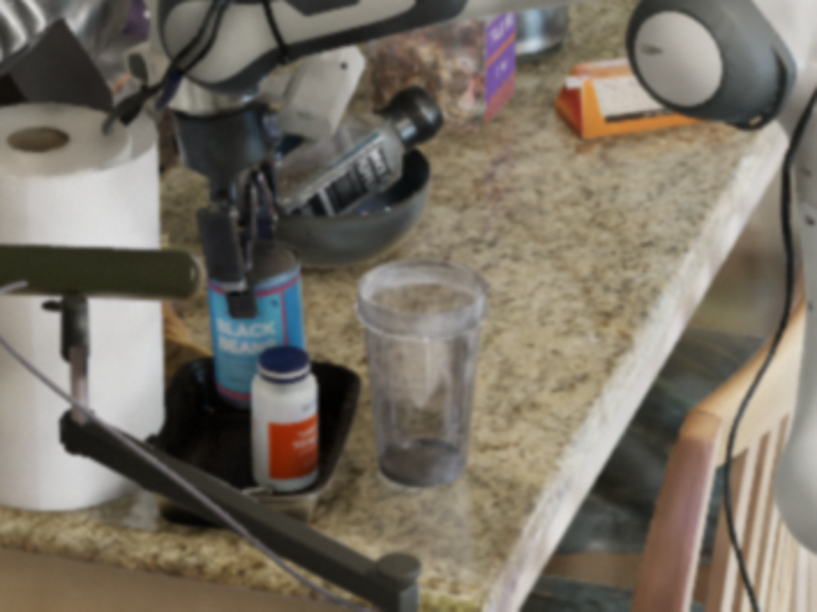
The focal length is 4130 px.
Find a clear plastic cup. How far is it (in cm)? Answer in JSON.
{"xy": [428, 366], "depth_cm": 315.1}
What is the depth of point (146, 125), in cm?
317.0
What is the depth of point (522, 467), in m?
3.24
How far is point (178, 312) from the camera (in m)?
3.48
